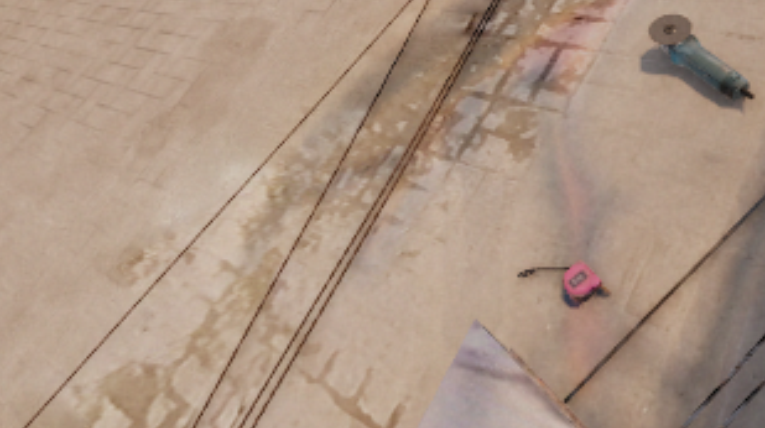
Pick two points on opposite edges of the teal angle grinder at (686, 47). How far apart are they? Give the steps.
Physical span ≈ 27.9 cm
Edge pixels: (658, 17), (737, 100)
Span in the image = √((737 - 658)² + (100 - 17)²) = 115 px
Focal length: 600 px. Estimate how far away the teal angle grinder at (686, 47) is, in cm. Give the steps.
Depth = focal length · physical span / span in the image = 600 · 27.9 / 115 = 145.6 cm
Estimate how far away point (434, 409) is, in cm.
90.3
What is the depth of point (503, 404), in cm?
86.5
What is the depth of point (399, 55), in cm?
190.4
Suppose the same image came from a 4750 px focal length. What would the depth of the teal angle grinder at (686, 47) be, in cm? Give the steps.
Depth = focal length · physical span / span in the image = 4750 · 27.9 / 115 = 1152.4 cm
